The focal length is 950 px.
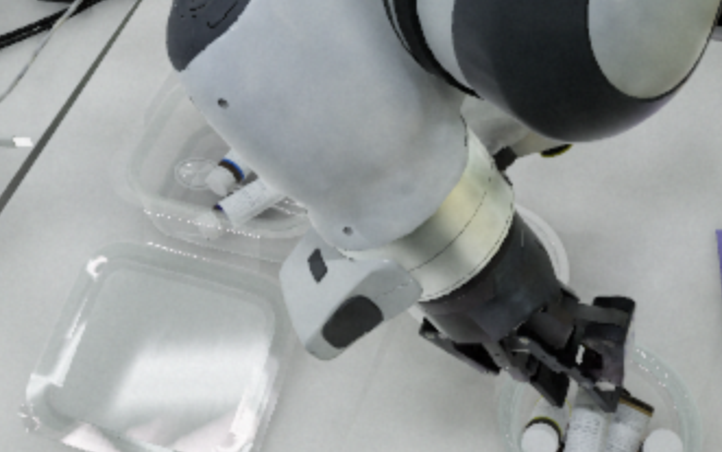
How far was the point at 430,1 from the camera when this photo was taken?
37.0 centimetres

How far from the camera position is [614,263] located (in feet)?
2.396

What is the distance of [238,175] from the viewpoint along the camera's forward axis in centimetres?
77.9

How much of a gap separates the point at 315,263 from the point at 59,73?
20.19 inches

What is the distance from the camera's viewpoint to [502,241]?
462mm

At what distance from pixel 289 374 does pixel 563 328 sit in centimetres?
25.5

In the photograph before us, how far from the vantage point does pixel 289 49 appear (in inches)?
14.30

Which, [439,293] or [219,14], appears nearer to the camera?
[219,14]

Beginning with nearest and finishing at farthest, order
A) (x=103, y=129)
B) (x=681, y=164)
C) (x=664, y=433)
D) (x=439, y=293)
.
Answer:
(x=439, y=293) → (x=664, y=433) → (x=681, y=164) → (x=103, y=129)

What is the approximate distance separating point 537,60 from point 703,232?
0.470 meters

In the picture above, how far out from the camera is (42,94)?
2.869 ft

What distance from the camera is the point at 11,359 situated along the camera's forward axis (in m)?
0.713

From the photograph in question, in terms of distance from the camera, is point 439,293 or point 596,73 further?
point 439,293

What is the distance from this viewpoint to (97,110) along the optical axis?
0.859m

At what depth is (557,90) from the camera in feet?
1.091

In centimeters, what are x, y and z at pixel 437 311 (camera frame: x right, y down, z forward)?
(3.9, 4.3, 47.9)

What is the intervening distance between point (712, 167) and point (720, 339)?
0.165 metres

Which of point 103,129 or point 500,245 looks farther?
point 103,129

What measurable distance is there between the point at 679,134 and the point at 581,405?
1.041 ft

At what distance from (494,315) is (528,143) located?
9.0 cm

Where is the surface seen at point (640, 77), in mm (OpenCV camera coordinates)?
(98, -52, 331)

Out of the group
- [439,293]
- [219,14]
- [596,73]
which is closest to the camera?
[596,73]

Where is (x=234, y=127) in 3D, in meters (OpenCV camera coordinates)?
(-0.051, -0.040, 0.386)
